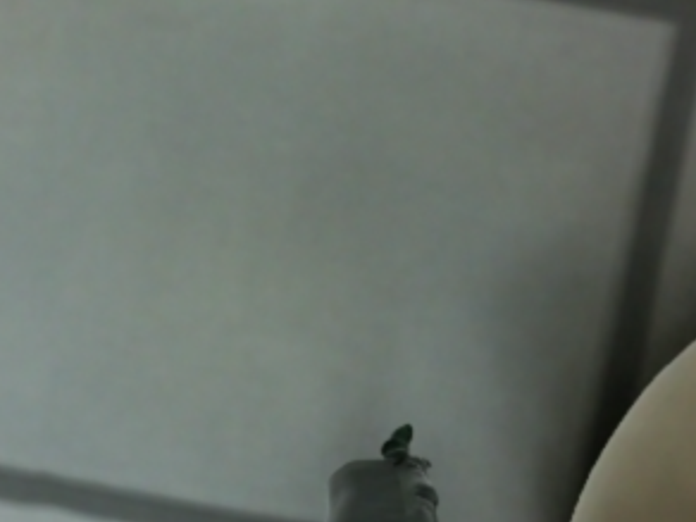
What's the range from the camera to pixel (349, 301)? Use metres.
Estimated at 0.133 m.
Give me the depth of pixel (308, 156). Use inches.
Its depth is about 5.2 in.
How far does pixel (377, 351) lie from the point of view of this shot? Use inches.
About 5.3 in from the camera.
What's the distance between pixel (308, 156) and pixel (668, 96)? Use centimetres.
Best guess: 2.4 cm.
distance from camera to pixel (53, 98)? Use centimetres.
The depth is 13.1 cm.
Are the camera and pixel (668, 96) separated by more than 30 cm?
no
